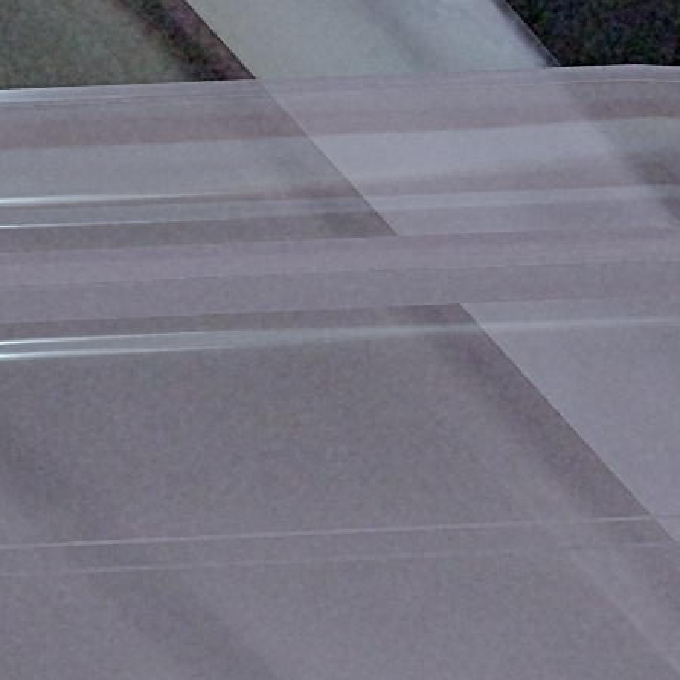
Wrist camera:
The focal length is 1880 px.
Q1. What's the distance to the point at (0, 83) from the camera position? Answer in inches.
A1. 7.4 inches

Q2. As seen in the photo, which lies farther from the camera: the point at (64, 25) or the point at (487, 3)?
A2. The point at (487, 3)

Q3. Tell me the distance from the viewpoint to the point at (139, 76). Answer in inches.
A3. 7.3 inches

